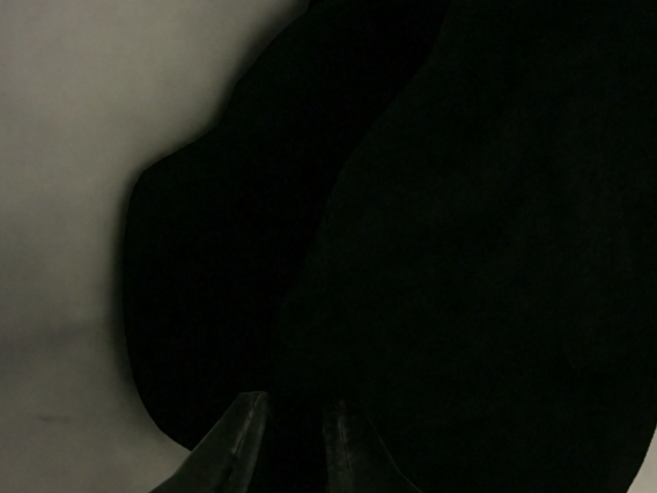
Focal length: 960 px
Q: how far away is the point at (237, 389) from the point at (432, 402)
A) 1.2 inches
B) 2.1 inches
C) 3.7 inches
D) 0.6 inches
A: B
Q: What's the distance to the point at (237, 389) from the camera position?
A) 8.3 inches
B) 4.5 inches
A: A
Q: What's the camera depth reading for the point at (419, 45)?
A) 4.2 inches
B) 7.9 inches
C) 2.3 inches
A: B
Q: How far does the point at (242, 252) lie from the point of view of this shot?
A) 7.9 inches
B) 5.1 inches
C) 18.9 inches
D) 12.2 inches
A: A
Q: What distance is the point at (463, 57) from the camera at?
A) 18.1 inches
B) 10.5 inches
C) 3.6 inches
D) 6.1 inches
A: D
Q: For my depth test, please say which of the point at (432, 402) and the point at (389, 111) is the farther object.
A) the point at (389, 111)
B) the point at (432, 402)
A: B
